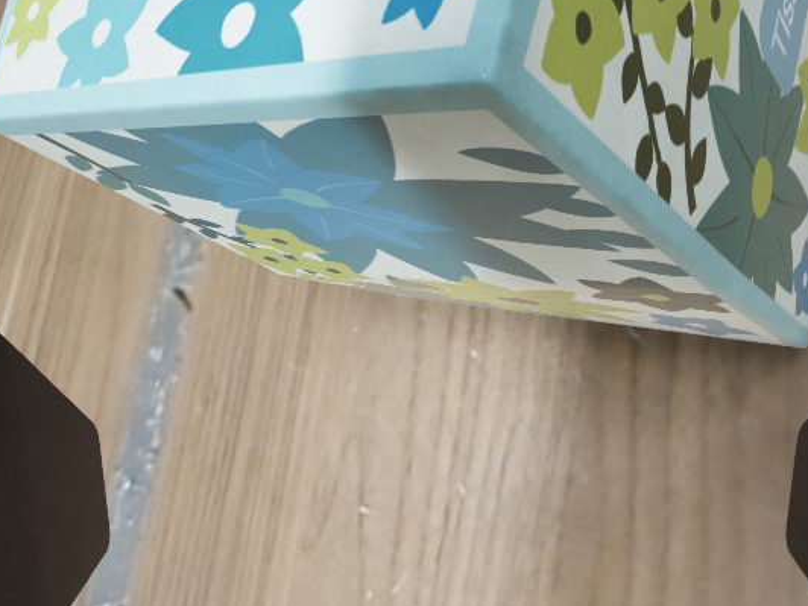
What's the hand-relative offset to the spot at <621, 550> (centimeters)? Just the number. Use signs: + is right and up and forward.
4.0, -7.2, 11.1
Operator question: is the spot at <257, 544> to the gripper's left in this view?
Yes.
pointing line of jaws within 3 cm of the spot at <775, 116>
No.
From the fingertips, how far forward (along the gripper axis) is the spot at <257, 544> (centimeters)? Just the number.
16.3
Along the gripper's forward direction, how far do the fingertips have left to the spot at <775, 116> (centimeters)? Just the number.
9.0
Robot, how far up or down in your own frame do you need to shift to line up with the spot at <257, 544> (centimeters)? Just the number. Count up as positive.
-10.1
